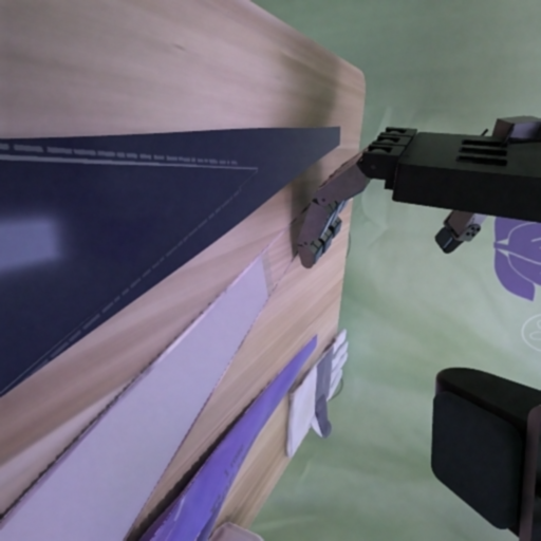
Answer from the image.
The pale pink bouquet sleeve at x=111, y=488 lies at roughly 22.4 centimeters from the camera.
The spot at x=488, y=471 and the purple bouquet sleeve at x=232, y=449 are 31.9 centimeters apart.
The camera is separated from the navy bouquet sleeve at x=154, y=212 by 20.8 centimeters.
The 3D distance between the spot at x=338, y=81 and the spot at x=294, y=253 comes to 22.1 centimeters.
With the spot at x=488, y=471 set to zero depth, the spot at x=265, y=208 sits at 26.2 centimeters.
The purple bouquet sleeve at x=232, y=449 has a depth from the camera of 34.0 centimeters.
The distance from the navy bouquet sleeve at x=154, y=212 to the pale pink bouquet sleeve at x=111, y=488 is 18.5 centimeters.
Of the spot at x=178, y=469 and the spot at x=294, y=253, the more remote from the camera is the spot at x=294, y=253.
